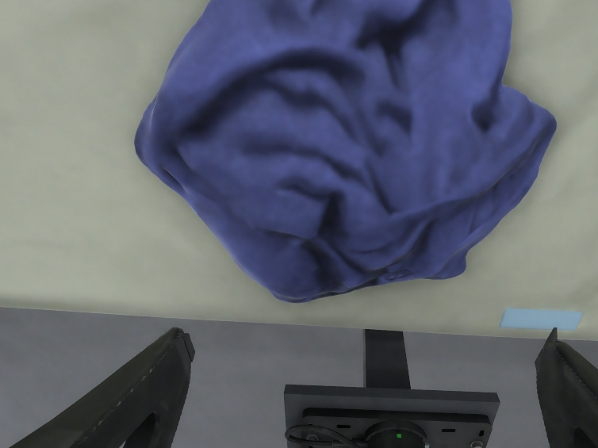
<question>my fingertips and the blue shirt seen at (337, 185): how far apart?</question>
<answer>~0.121 m</answer>
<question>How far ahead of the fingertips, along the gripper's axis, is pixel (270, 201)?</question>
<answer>~0.115 m</answer>
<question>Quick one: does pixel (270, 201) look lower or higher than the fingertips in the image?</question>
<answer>higher</answer>
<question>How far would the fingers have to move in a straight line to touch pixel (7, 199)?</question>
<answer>~0.350 m</answer>
